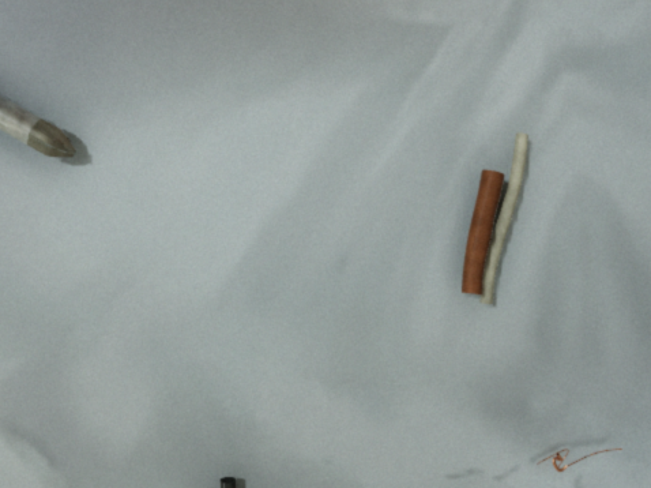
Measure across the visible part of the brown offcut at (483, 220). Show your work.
Real size ≈ 2.3 cm
Edge pixels: (469, 293), (493, 170)
Apparent size = sqrt((493 - 469)^2 + (293 - 170)^2) = 125 px
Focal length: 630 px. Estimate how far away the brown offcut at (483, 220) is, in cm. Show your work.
Distance from the camera = focal length * real size / apparent size = 630 * 2.3 / 125 = 11.6 cm
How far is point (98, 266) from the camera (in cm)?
11.6
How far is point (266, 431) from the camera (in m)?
0.115
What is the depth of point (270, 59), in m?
0.118
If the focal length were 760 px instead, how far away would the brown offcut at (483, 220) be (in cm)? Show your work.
Distance from the camera = focal length * real size / apparent size = 760 * 2.3 / 125 = 14.0 cm
